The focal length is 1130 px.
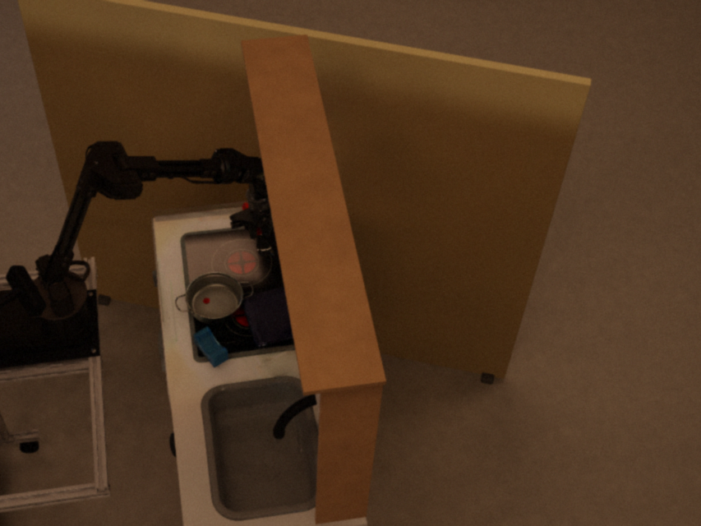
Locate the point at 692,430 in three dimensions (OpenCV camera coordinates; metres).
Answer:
(0.800, 0.391, 2.665)

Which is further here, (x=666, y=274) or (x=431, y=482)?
(x=666, y=274)

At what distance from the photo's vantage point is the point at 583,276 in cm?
291.9

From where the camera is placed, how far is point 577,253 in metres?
2.96

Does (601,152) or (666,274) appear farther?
(601,152)

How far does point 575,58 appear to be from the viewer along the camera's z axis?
11.169 ft

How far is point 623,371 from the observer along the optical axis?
9.036 feet

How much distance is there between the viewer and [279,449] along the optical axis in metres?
1.91

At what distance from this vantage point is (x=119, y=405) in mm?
2637

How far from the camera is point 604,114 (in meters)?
3.27

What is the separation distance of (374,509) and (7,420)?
86.7cm

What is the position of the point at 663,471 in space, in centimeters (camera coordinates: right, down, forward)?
(71.4, 47.5, 259.8)

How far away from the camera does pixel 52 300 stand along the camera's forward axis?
1.83 m

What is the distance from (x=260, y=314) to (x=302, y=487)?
1.010ft

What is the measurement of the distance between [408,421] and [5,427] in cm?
90.8

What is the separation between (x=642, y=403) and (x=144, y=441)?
117.2 centimetres

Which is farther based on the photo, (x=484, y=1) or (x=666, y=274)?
(x=484, y=1)

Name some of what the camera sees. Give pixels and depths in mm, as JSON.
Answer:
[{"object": "silver metal pot", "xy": [201, 288], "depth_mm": 2008}, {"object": "blue block", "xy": [200, 339], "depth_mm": 1920}]
